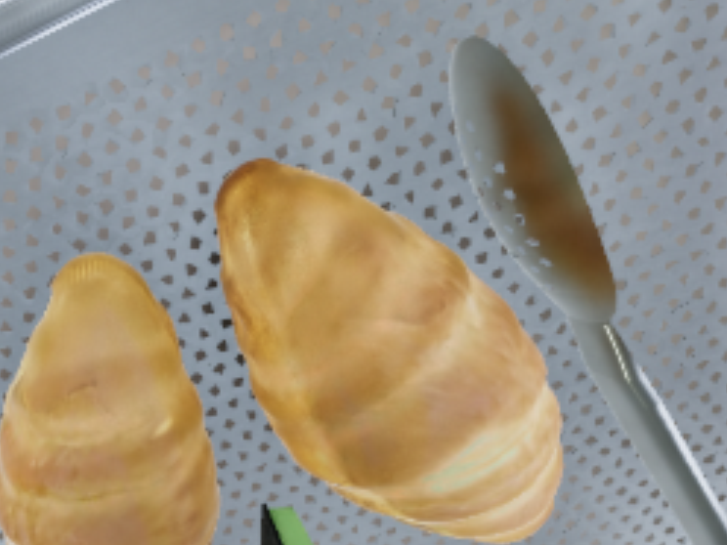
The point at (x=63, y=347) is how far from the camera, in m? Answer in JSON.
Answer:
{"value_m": 0.121}
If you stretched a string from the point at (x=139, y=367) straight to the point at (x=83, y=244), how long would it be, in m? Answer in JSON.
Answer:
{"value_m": 0.048}
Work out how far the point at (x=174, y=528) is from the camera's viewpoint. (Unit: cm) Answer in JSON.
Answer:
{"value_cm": 13.0}
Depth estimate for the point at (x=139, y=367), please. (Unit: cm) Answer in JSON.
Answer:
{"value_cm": 12.8}
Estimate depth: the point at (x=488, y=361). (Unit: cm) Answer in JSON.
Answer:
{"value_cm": 15.9}
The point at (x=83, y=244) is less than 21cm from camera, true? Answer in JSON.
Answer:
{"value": true}
